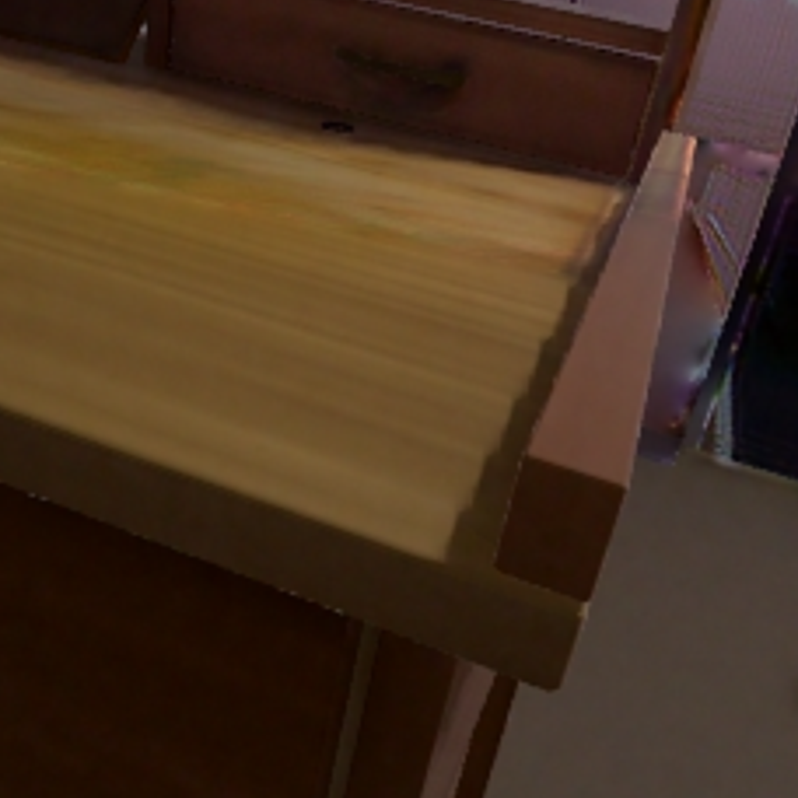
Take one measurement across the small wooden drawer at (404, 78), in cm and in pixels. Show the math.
True size ≈ 5.7 cm
Edge pixels: (395, 122), (420, 11)
Size in pixels = sqrt((420 - 395)^2 + (122 - 11)^2) = 114 px
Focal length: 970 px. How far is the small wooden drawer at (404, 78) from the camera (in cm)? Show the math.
Distance = focal length * true size / size in pixels = 970 * 5.7 / 114 = 48.5 cm
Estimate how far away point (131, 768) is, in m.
0.226
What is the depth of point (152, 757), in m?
0.222
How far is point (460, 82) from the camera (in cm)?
50.4
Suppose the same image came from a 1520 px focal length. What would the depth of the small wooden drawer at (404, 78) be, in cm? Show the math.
Distance = focal length * true size / size in pixels = 1520 * 5.7 / 114 = 76.0 cm
